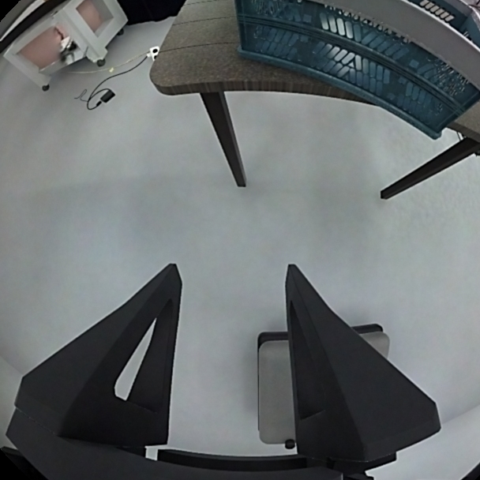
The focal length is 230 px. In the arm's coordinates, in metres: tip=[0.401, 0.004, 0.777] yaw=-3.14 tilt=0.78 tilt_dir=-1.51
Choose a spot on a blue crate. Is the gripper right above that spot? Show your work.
Blue crate: pixel (337, 35)
Going straight down, the gripper lands at: (262, 258)
Gap right in the picture ≈ 0.093 m
Gap up in the picture ≈ 0.229 m
Picture right, in the arm's axes = (cos(yaw), sin(yaw)) = (cos(-3.14), sin(-3.14)) = (-1.000, -0.002)
Picture up, in the arm's axes = (-sin(yaw), cos(yaw)) = (0.002, -1.000)
Move = gap right * picture right + gap up * picture up = 0.093 * (-1.000, -0.002) + 0.229 * (0.002, -1.000) = (-0.093, -0.229) m
Goal = tip + move = (0.401, 0.004) + (-0.093, -0.229) = (0.308, -0.225) m
Length of the move = sqrt((-0.093)^2 + (-0.229)^2) = 0.247 m
Lined up (within 0.02 m)? 0.247 >= 0.02, so no
